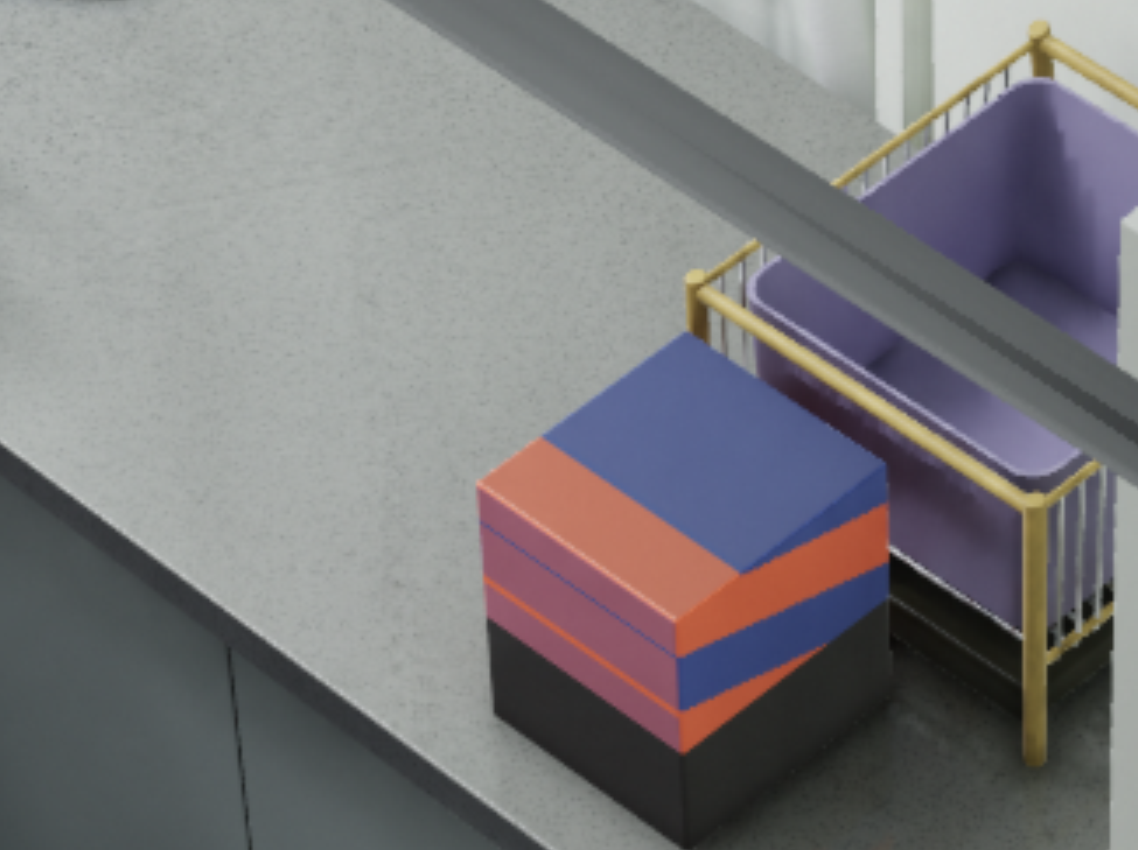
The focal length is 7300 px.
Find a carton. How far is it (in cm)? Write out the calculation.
Position in the image: (730, 582)
Endpoints: (560, 422), (815, 751)
Apparent size = sqrt((815 - 560)^2 + (751 - 422)^2) = 416 px
Real size ≈ 26.2 cm
Depth = focal length * real size / apparent size = 7300 * 26.2 / 416 = 459.8 cm
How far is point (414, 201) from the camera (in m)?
4.83
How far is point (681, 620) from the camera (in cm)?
426.8
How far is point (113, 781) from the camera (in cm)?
487.6
